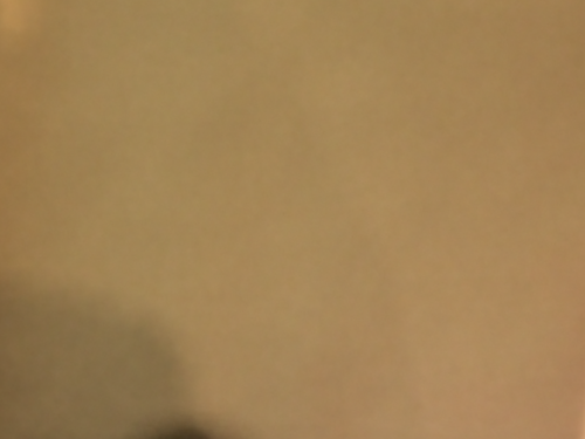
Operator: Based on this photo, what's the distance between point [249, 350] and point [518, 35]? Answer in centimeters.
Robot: 5.3
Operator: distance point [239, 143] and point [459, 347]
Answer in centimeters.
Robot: 4.3
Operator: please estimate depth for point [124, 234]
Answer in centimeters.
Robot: 9.9
